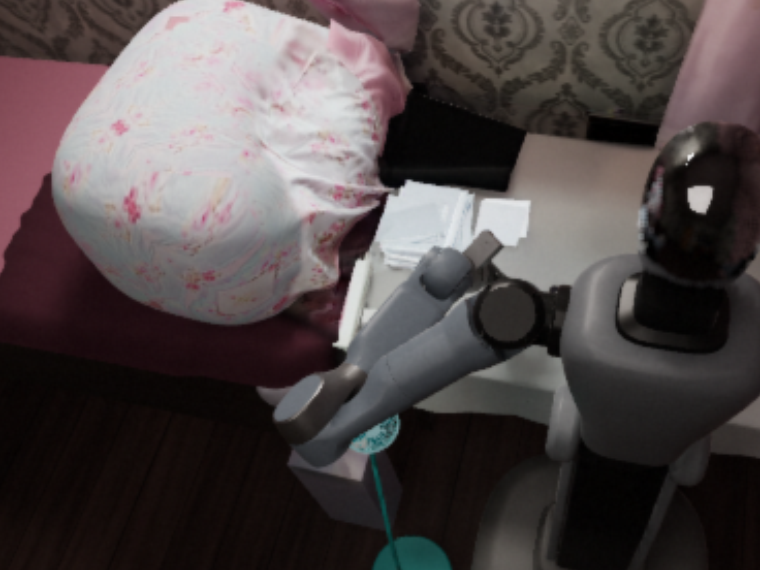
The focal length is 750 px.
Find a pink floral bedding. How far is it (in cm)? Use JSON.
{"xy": [207, 191], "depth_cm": 141.0}
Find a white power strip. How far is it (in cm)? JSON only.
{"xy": [360, 273], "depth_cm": 170.4}
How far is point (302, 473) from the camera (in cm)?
183.5
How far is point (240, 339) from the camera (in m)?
1.666
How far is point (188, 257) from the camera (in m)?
1.442
